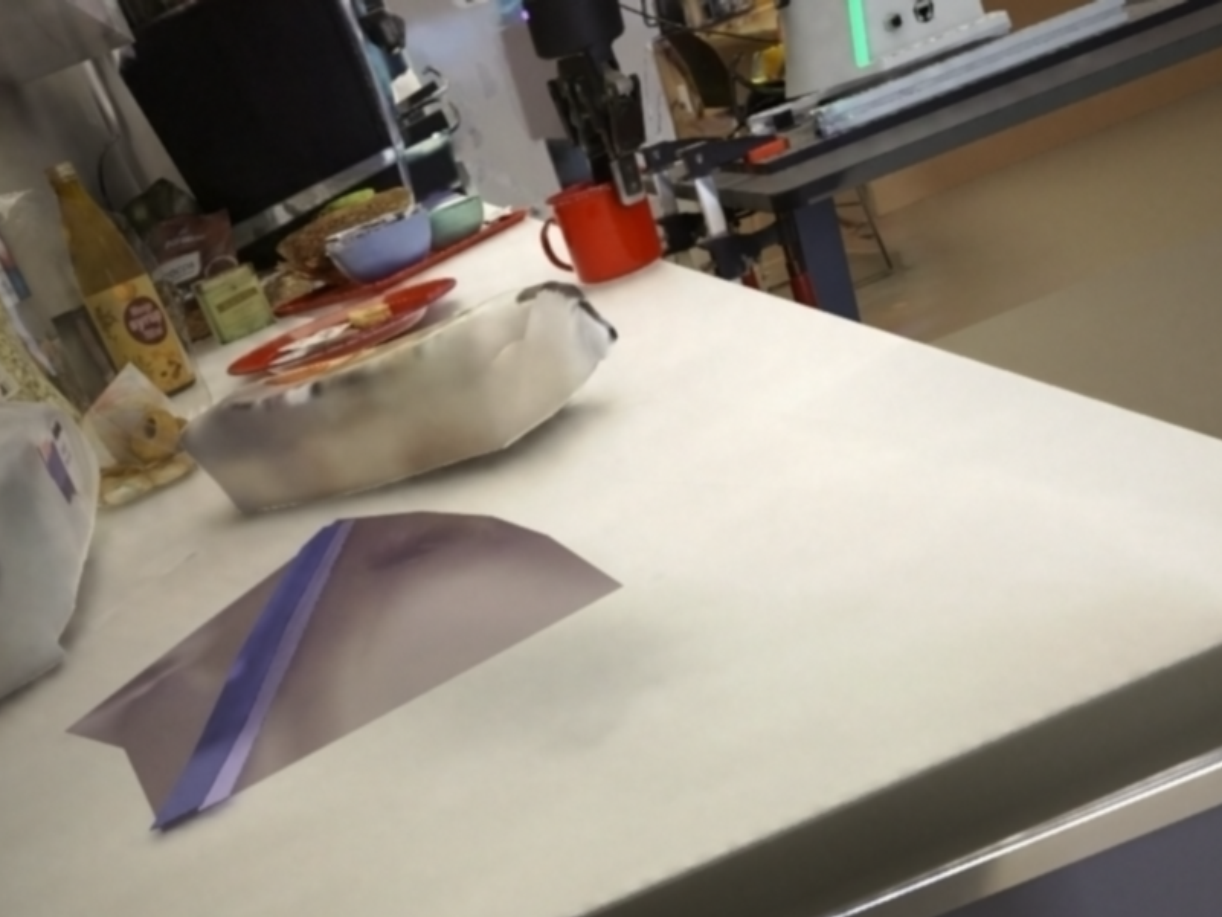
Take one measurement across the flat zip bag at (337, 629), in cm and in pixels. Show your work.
Physical size ≈ 19.4 cm
Edges: (118, 747), (527, 528)
Apparent size = √((527 − 118)² + (747 − 528)²) = 464 px
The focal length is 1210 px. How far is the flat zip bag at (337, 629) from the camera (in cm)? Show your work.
Depth = focal length × physical size ÷ apparent size = 1210 × 19.4 ÷ 464 = 50.6 cm
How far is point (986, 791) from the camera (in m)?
0.297
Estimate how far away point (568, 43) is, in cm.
94.3
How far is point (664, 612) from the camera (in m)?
0.420
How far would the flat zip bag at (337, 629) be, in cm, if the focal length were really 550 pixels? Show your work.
Depth = focal length × physical size ÷ apparent size = 550 × 19.4 ÷ 464 = 23.0 cm
